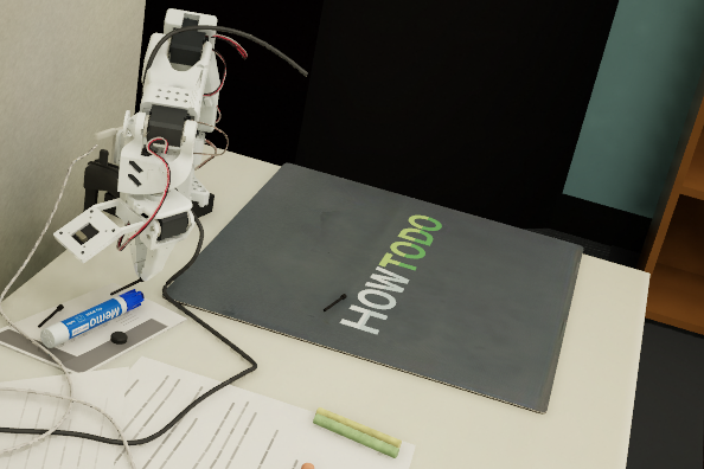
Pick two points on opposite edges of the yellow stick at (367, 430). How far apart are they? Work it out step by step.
True size: about 8.1 cm
Endpoints: (316, 409), (400, 444)
Size in the image = sqrt((400 - 316)^2 + (444 - 409)^2) = 91 px
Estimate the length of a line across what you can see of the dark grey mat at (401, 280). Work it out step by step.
True size: about 39.7 cm
Endpoints: (225, 227), (565, 331)
Size in the image = sqrt((565 - 225)^2 + (331 - 227)^2) = 356 px
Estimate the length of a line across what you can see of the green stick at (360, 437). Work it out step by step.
True size: about 8.1 cm
Endpoints: (314, 418), (398, 453)
Size in the image = sqrt((398 - 314)^2 + (453 - 418)^2) = 91 px
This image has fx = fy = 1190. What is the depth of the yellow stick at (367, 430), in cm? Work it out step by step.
Distance from the camera = focal length * true size / size in the image = 1190 * 8.1 / 91 = 105.9 cm
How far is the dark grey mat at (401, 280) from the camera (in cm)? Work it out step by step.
Distance from the camera = focal length * true size / size in the image = 1190 * 39.7 / 356 = 132.7 cm
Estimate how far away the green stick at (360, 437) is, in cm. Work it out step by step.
Distance from the camera = focal length * true size / size in the image = 1190 * 8.1 / 91 = 105.9 cm
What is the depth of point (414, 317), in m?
1.25
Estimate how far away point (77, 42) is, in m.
1.40
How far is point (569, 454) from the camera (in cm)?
108.8
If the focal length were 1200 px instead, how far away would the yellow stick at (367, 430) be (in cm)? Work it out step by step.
Distance from the camera = focal length * true size / size in the image = 1200 * 8.1 / 91 = 106.8 cm
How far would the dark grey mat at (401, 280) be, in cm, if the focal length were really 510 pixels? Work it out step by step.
Distance from the camera = focal length * true size / size in the image = 510 * 39.7 / 356 = 56.9 cm
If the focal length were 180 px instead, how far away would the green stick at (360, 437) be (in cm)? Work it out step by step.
Distance from the camera = focal length * true size / size in the image = 180 * 8.1 / 91 = 16.0 cm
